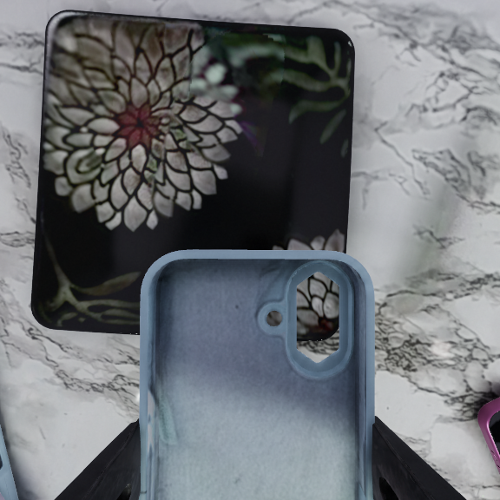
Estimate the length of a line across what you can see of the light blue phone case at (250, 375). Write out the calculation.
Actual span ≈ 7.5 cm
Opposite edges: (139, 375), (375, 375)
Apparent span = 375 - 139 = 236 px
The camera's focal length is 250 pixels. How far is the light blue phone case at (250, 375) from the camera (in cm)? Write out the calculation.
Depth = focal length × actual span / apparent span = 250 × 7.5 / 236 = 7.9 cm
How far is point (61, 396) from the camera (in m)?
0.177
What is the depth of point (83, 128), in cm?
16.1
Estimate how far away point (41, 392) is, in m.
0.176
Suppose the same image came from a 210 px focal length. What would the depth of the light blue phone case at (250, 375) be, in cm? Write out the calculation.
Depth = focal length × actual span / apparent span = 210 × 7.5 / 236 = 6.7 cm
